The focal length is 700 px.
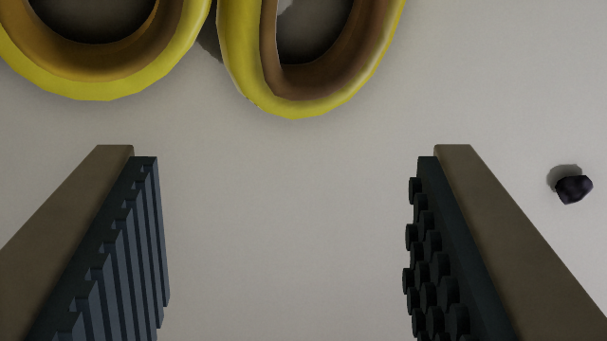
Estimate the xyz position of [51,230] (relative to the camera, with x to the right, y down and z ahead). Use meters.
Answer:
(-0.022, 0.005, 0.061)

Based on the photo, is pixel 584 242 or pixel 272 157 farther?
pixel 584 242

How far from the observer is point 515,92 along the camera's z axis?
0.486ft

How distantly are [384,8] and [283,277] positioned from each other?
0.237ft

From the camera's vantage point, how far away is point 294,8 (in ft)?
0.419

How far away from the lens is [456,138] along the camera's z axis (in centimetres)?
15.2

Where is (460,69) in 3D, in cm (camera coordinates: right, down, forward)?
(3.2, -2.1, 14.2)

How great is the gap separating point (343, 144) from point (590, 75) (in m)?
0.055

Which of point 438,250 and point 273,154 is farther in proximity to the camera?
point 273,154

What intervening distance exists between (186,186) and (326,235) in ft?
0.116

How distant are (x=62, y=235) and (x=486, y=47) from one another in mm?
103

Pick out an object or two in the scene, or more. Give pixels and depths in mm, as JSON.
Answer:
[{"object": "tiny black scrap", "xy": [576, 191], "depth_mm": 163}, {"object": "yellow scissors", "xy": [312, 84], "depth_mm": 126}]

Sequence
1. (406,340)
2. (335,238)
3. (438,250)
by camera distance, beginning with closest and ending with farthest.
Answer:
(438,250) < (335,238) < (406,340)

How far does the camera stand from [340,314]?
0.176m

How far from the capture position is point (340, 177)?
151mm

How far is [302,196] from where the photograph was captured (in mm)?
152

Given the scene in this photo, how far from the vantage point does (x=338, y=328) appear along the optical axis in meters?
0.178

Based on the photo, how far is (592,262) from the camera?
184 mm
